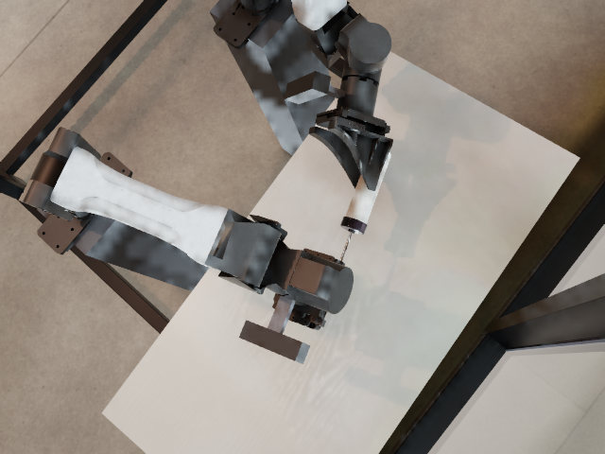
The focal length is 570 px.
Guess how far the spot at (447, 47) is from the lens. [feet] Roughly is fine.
6
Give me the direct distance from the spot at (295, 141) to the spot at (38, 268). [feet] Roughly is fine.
3
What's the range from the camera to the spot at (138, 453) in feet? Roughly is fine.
5
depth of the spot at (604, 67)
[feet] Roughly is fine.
6
